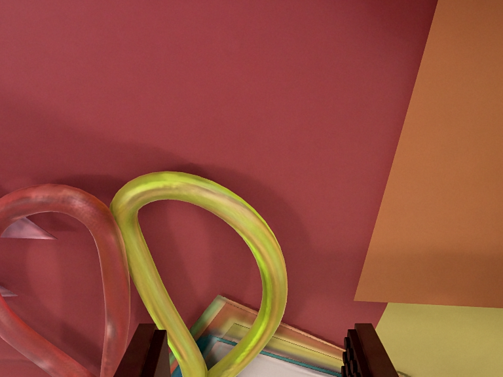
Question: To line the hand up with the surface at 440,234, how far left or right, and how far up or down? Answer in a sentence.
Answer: Depth aside, aligning with the surface at 440,234 needs a move of 66 millimetres to the right and 14 millimetres up.

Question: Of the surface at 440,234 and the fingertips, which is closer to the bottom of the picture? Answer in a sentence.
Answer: The fingertips are nearer the bottom of the picture than the surface at 440,234.

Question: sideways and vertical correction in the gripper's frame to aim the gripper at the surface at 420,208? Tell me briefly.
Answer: Shift 57 millimetres to the right and 25 millimetres up.

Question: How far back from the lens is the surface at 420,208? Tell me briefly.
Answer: The surface at 420,208 is at a depth of 148 millimetres.

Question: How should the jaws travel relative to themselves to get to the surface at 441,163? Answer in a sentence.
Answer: In the tool frame, the surface at 441,163 is offset from the fingertips by 60 millimetres to the right, 41 millimetres up and 39 millimetres forward.

